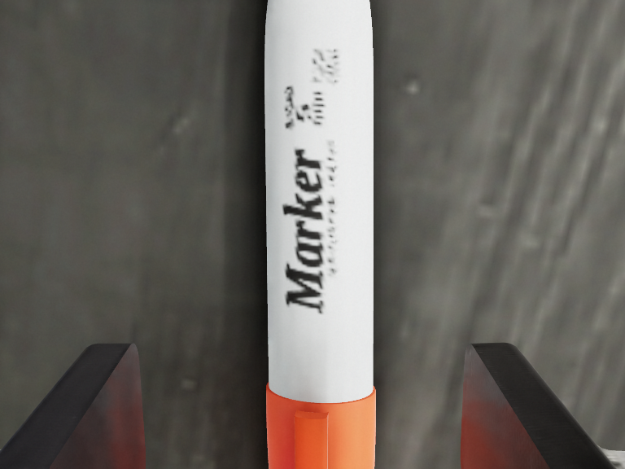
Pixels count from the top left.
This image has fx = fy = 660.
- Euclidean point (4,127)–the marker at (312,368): 3.1 inches
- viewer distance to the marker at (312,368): 5.0 inches
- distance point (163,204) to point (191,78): 1.0 inches
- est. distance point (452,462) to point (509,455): 3.2 inches
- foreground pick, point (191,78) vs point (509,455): point (509,455)
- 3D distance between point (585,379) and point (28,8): 5.5 inches
